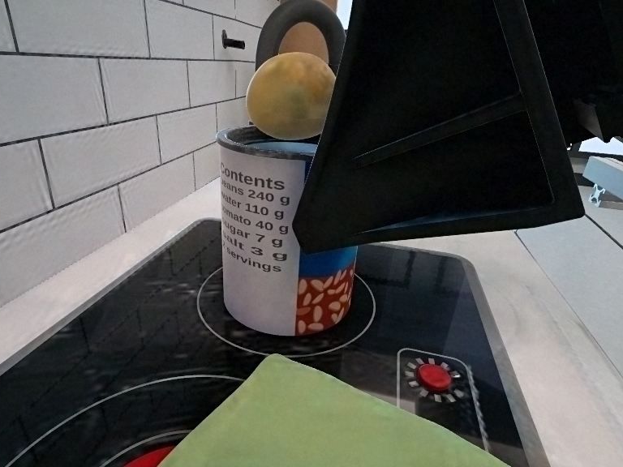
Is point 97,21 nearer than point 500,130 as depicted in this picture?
No

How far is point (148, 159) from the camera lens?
0.27 metres

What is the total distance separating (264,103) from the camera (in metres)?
0.13

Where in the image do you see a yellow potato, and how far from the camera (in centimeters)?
[277,91], 13.1 centimeters

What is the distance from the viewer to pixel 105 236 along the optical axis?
0.23 metres

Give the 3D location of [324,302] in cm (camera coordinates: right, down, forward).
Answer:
(0.5, 3.0, 16.0)

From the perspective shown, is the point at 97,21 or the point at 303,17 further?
the point at 303,17

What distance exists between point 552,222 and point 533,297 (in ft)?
0.55

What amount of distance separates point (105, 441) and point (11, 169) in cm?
13.3

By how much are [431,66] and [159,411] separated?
132 mm

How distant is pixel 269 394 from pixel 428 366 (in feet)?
0.22

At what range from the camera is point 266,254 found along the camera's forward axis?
14.6 centimetres

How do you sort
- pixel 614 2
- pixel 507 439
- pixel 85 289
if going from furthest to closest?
pixel 85 289, pixel 507 439, pixel 614 2

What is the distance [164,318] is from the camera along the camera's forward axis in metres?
0.17

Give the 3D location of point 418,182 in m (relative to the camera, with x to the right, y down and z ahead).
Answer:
(0.028, -0.013, 0.099)

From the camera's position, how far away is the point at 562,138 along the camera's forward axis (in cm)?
6.8

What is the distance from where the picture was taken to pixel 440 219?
9.2cm

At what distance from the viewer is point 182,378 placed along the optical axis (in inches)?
5.40
